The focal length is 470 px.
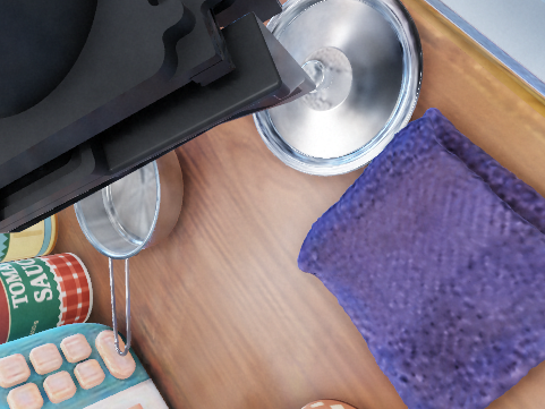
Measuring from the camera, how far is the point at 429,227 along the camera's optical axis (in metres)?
0.209

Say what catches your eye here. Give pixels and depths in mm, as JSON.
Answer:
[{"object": "purple folded cloth", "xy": [519, 271], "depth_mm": 194}, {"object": "silver metal pan", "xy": [143, 210], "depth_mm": 340}]

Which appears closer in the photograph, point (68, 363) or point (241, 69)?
point (241, 69)

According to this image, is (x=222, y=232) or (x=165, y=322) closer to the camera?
(x=222, y=232)

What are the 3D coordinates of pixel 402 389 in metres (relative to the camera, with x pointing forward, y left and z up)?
(0.226, -0.061, -0.086)

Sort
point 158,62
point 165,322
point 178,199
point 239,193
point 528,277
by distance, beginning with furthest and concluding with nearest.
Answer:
point 165,322
point 178,199
point 239,193
point 528,277
point 158,62

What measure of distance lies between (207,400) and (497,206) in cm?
22.5

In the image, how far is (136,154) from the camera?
0.122 m

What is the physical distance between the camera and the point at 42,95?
102 mm

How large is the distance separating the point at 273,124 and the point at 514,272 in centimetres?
14.0

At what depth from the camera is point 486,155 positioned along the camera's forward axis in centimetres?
20.2

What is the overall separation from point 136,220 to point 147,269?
1.47 inches

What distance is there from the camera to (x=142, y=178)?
338 millimetres

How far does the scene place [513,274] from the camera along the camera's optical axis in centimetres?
19.5

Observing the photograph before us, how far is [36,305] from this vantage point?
13.70 inches

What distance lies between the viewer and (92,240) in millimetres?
334

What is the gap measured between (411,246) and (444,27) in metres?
0.098

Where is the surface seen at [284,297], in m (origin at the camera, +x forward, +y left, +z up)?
(0.274, -0.007, -0.054)
